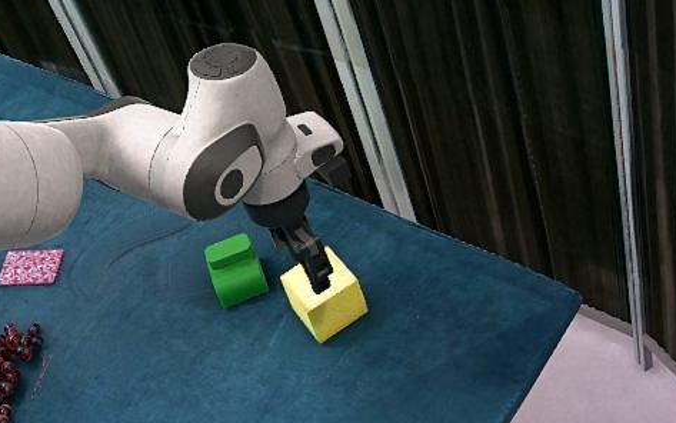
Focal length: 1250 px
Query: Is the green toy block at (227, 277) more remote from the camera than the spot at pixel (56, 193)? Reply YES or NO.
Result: YES
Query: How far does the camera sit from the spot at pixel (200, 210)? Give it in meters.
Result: 1.24 m
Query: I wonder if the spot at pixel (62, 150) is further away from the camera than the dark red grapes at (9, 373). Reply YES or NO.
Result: NO
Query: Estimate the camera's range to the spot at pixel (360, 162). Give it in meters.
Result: 2.35 m
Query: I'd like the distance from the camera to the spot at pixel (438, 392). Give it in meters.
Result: 1.48 m
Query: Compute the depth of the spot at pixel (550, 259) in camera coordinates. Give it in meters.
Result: 2.22 m
